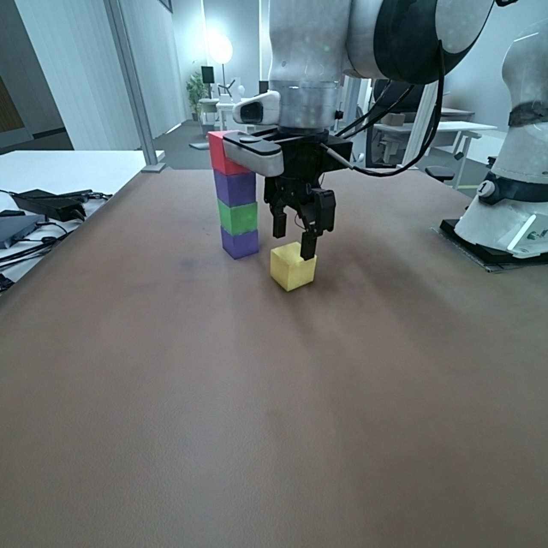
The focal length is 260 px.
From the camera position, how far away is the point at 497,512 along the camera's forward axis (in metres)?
0.236

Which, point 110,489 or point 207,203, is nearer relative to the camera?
point 110,489

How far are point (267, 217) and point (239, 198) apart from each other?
0.247 metres

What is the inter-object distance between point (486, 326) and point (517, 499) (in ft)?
0.796

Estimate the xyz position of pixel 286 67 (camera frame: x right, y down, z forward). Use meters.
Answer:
(0.013, -0.228, 0.287)

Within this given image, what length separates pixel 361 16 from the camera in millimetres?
267

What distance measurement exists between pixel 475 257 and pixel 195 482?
66.1 cm

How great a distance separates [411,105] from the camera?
5.880ft

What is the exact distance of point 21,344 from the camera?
1.221 ft

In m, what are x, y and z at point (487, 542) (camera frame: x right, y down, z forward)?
(0.181, 0.227, 0.221)

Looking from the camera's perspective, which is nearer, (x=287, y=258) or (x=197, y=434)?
(x=197, y=434)

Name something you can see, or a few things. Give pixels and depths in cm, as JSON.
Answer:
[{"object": "black power adapter", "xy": [64, 204], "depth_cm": 70.3}, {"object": "green cube", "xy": [248, 219], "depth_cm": 52.2}, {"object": "yellow cube", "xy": [291, 274], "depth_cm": 45.5}, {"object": "blue-purple cube", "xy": [233, 244], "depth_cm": 53.2}]

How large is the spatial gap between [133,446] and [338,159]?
1.311 feet

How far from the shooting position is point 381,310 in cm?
44.2

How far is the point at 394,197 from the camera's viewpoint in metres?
0.874

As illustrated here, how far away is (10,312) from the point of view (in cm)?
42.1

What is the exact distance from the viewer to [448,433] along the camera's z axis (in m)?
0.289

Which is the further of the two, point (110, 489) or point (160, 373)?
point (160, 373)
